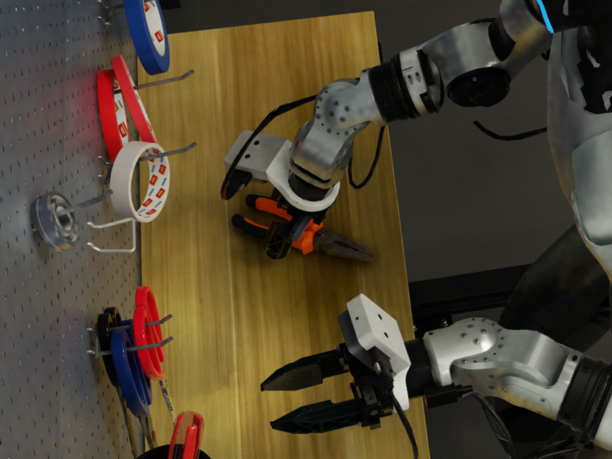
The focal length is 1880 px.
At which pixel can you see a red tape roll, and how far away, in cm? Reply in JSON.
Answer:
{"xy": [142, 115], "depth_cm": 188.4}

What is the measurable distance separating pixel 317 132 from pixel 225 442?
0.33 m

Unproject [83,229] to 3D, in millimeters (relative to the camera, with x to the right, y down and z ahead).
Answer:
(-204, 0, 1726)

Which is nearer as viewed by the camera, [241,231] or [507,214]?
[241,231]

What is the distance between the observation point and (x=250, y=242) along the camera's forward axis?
6.783 ft

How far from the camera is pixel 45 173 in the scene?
156.4cm

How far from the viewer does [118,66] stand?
6.237 feet

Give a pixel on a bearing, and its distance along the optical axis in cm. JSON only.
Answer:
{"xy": [50, 224], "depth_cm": 146.7}

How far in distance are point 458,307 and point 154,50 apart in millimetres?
806

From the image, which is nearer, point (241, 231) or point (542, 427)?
point (241, 231)

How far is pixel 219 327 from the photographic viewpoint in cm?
200.2

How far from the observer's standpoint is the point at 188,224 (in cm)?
209.1

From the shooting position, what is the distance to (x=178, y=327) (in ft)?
6.58

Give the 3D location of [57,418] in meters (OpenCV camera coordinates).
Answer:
(-0.197, 0.150, 1.489)

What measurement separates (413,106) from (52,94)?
1.265 feet

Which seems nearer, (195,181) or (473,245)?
(195,181)

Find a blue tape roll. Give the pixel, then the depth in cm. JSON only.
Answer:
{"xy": [153, 39], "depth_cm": 204.4}

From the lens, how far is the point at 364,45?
2230mm

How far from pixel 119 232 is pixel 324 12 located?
1296mm

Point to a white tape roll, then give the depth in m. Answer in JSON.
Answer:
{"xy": [122, 170], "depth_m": 1.843}

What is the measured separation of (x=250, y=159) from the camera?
1958 mm
